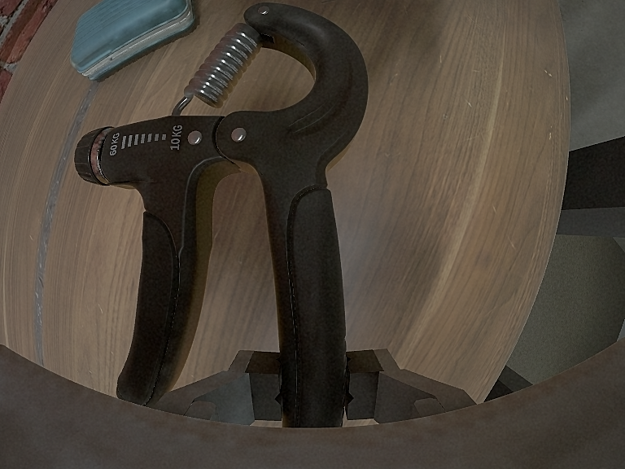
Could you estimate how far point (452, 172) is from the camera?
7.14 inches

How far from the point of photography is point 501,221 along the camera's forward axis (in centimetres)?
18.3

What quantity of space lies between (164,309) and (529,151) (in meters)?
0.281

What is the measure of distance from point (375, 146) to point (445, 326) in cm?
14.6

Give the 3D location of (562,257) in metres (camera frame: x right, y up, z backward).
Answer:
(1.427, -0.132, -1.069)

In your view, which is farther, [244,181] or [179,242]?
[244,181]

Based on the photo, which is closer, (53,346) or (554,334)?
(53,346)

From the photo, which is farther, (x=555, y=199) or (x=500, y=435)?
(x=555, y=199)

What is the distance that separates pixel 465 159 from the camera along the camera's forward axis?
181 mm

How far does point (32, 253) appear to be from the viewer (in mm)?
180

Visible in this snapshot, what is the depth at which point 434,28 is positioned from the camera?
0.582 ft

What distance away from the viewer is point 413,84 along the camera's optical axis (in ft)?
0.588

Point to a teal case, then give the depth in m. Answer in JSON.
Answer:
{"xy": [103, 24], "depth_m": 0.127}

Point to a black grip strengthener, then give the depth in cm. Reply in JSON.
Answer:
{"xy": [164, 334], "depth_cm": 6.5}

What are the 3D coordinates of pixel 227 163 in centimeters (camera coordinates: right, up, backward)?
(-2.4, 2.0, -7.1)

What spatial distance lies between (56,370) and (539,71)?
0.636 metres

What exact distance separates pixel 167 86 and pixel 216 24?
0.233 feet

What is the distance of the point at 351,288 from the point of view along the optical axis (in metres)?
0.183

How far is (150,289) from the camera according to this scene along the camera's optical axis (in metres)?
0.065
